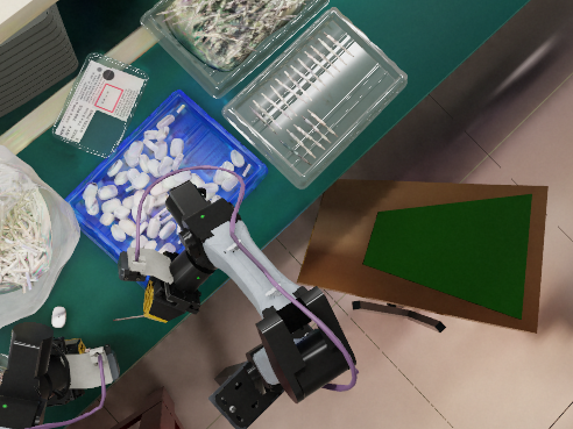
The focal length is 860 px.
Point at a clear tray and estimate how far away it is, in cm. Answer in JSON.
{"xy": [373, 79], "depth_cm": 160.8}
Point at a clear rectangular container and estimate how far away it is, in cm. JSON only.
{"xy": [94, 128], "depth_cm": 151.8}
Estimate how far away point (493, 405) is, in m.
2.244
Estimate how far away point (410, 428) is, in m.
2.203
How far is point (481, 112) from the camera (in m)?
2.445
